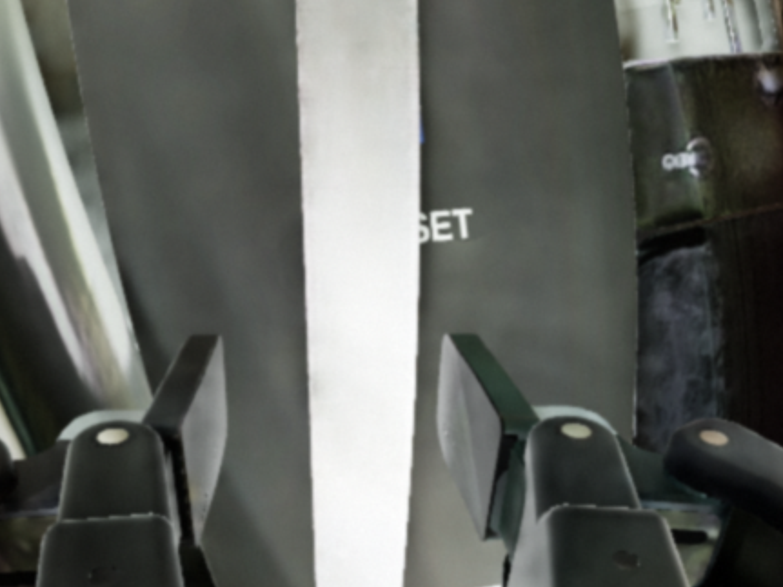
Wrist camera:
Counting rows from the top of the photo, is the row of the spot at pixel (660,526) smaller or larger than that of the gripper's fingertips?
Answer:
larger
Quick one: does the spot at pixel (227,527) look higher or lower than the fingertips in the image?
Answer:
lower
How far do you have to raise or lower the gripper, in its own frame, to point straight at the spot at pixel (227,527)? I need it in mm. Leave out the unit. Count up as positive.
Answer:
-57
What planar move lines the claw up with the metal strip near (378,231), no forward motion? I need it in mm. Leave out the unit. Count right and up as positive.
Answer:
[+10, +26]
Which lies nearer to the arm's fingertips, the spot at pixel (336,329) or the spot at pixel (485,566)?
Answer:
spot at pixel (336,329)
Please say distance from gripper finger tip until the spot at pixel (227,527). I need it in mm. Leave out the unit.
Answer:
68
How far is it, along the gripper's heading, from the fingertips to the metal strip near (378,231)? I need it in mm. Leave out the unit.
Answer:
20
